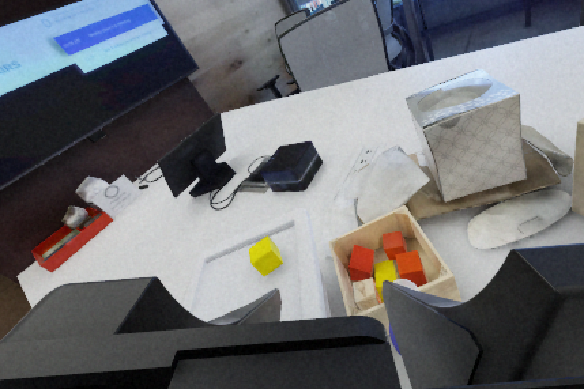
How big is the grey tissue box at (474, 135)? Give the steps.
Actual size ≈ 16.3 cm
Edges: (456, 77), (491, 187)
Size in the image = sqrt((491 - 456)^2 + (187 - 77)^2) = 115 px
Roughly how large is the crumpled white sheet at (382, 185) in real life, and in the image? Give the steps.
Actual size ≈ 12.4 cm
Edges: (356, 208), (413, 161)
Size in the image = sqrt((413 - 356)^2 + (208 - 161)^2) = 74 px
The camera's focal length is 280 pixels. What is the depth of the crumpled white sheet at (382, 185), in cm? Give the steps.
Depth = focal length * actual size / size in the image = 280 * 12.4 / 74 = 46.9 cm
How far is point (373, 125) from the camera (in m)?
0.78
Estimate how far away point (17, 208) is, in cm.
112.3
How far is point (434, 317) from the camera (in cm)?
8.6
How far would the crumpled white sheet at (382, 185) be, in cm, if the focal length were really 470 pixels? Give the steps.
Depth = focal length * actual size / size in the image = 470 * 12.4 / 74 = 78.8 cm
